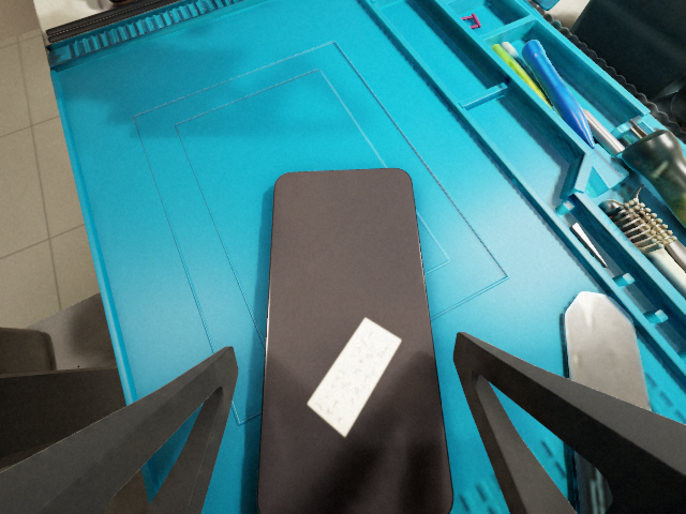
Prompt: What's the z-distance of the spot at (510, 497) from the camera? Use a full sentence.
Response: The distance from the camera to the spot at (510, 497) comes out to 3.1 inches.

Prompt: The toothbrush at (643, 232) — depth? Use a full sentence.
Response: Along the camera's viewing axis, the toothbrush at (643, 232) is 5.3 inches out.

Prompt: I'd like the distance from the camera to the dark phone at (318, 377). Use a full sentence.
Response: Measured from the camera, the dark phone at (318, 377) is 4.6 inches away.

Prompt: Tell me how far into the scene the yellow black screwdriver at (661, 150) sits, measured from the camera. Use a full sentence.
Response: The yellow black screwdriver at (661, 150) appears at a camera distance of 5.4 inches.

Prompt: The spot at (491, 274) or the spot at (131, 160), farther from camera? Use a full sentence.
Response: From the camera's viewpoint, the farther of the spot at (491, 274) and the spot at (131, 160) is the spot at (131, 160).

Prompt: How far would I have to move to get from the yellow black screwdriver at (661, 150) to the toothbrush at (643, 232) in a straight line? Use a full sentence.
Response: Between the yellow black screwdriver at (661, 150) and the toothbrush at (643, 232), the distance is 1.7 inches.

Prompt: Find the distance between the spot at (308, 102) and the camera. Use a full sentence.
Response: The image puts the spot at (308, 102) at a depth of 7.1 inches.

